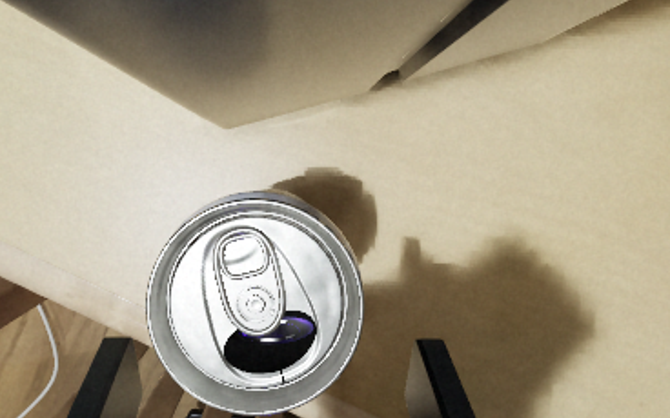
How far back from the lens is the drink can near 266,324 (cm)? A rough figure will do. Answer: 11
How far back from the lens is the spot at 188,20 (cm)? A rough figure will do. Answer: 8
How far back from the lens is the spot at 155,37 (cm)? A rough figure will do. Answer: 8
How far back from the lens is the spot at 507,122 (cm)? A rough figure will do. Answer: 27
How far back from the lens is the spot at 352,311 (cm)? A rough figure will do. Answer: 12
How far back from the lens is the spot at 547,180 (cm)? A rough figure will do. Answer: 27
